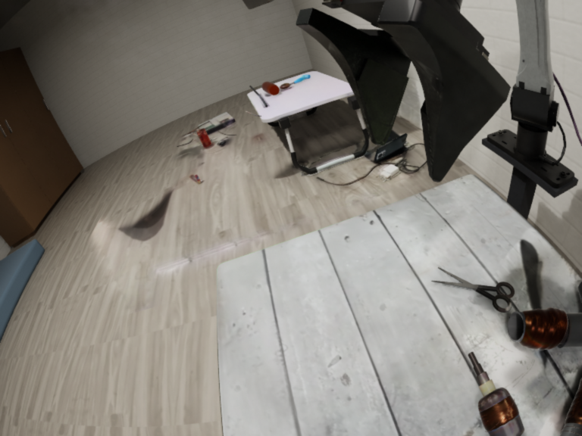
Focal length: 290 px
Is the small scissors at pixel (483,288) nearer the camera than the black flat slab at pixel (397,141), or is it the reverse? Tell me briefly.
Answer:
Should be the small scissors.
Would you say the spot at (532,188) is behind the copper wound armature at pixel (500,422), depth-wise, from the camera's view? Answer yes or no.
Answer:
Yes
between the spot at (241,418) and the spot at (483,428) which is further from camera
Tell me briefly.
Answer:
The spot at (241,418) is farther.
Along the viewing direction, how far away is the spot at (136,382)? Tell me briefly.
Answer:
About 632 millimeters from the camera.
